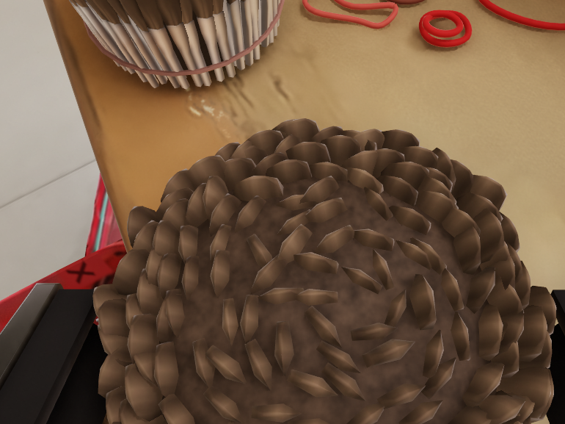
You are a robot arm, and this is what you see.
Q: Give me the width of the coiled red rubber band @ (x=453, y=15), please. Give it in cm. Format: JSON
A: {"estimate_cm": 1.3}
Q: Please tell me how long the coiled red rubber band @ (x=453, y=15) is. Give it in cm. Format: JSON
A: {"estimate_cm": 1.8}
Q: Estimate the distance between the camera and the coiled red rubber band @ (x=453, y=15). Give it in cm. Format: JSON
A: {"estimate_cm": 15.2}
